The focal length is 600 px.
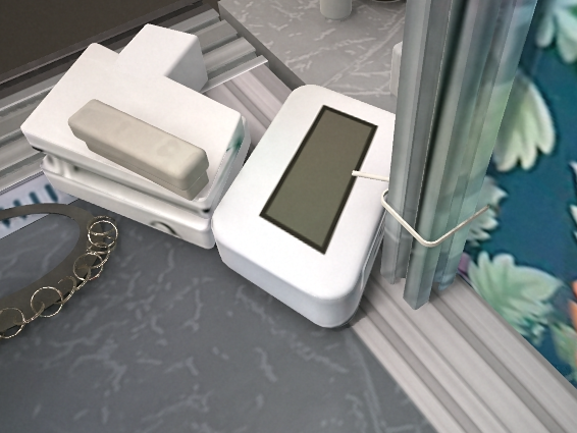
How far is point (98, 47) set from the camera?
1.447ft

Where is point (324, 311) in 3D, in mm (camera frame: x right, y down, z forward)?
(20, 51, 326)

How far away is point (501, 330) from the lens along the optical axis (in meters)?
0.34

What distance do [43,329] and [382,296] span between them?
19.9cm

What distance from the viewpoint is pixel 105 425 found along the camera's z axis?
328 millimetres

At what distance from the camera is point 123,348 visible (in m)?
0.35

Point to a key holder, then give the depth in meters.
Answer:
(47,291), 0.375 meters

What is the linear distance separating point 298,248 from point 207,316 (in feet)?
0.23

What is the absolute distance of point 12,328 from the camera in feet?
1.20

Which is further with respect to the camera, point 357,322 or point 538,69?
point 357,322

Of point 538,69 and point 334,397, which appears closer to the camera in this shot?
point 538,69

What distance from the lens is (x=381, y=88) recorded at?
0.47 m

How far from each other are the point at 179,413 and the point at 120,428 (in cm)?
3.1

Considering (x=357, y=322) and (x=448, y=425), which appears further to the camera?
(x=357, y=322)

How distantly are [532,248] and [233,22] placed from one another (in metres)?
0.36

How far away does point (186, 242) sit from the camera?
39.0cm

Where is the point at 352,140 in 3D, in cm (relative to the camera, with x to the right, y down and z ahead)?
(4.1, -4.9, 37.7)

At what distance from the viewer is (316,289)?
1.043 ft

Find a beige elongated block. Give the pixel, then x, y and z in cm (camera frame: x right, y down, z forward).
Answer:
(187, 166), at (-5.5, -2.8, 33.2)
